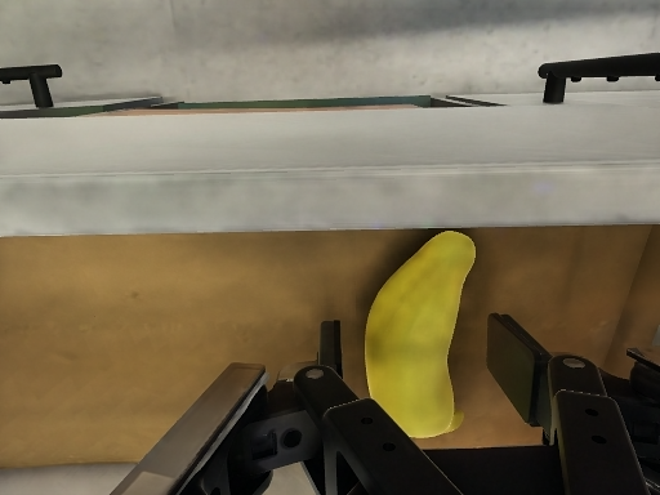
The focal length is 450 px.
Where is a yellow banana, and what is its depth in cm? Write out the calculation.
Location: (404, 339)
Opposite edges: (366, 329), (452, 335)
Apparent size = √((452 − 366)² + (335 − 329)²) = 86 px
True size ≈ 3.0 cm
Depth = focal length × true size / apparent size = 450 × 3.0 / 86 = 15.7 cm
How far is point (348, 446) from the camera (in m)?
0.086
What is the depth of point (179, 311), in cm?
17.7
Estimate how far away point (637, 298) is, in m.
0.170
